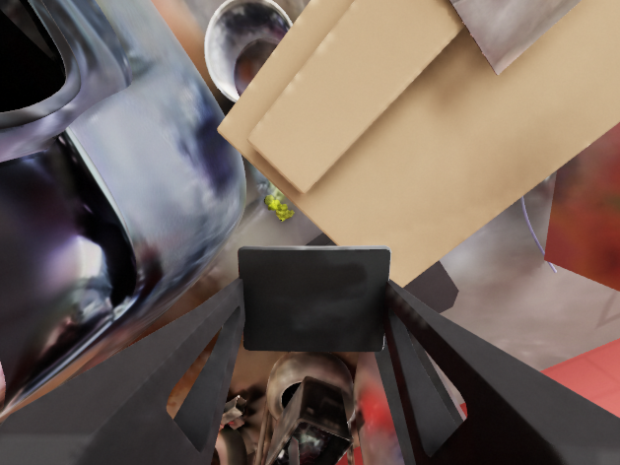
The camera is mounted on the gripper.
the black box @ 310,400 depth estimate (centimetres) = 111.7
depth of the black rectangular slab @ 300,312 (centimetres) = 10.6
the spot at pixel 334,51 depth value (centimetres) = 18.8
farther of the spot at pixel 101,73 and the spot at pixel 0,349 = spot at pixel 101,73
